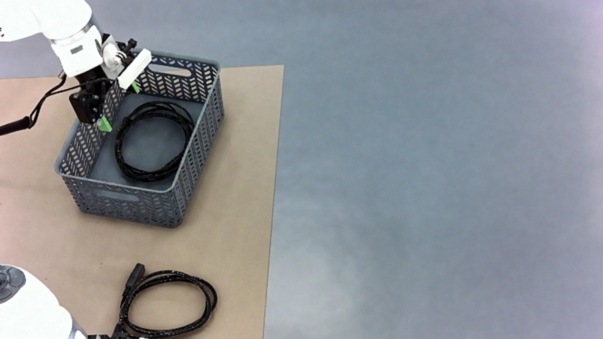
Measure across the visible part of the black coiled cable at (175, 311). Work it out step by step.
Real size ~ 16.0 cm
Edge pixels: (121, 300), (208, 318)
Apparent size = sqrt((208 - 121)**2 + (318 - 300)**2) = 89 px
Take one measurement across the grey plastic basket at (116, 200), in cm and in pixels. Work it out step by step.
Real size ~ 32.8 cm
Edge pixels: (109, 217), (173, 52)
Apparent size = sqrt((173 - 109)**2 + (217 - 52)**2) = 177 px
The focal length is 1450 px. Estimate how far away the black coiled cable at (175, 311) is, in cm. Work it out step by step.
Depth = focal length * real size / apparent size = 1450 * 16.0 / 89 = 260.7 cm
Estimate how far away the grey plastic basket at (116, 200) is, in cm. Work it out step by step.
Depth = focal length * real size / apparent size = 1450 * 32.8 / 177 = 268.7 cm
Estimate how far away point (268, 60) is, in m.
4.00
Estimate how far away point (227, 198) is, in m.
2.62
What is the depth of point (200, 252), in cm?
255.2
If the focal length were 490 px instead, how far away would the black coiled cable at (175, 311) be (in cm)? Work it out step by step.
Depth = focal length * real size / apparent size = 490 * 16.0 / 89 = 88.1 cm
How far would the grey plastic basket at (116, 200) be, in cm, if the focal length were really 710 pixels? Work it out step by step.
Depth = focal length * real size / apparent size = 710 * 32.8 / 177 = 131.6 cm
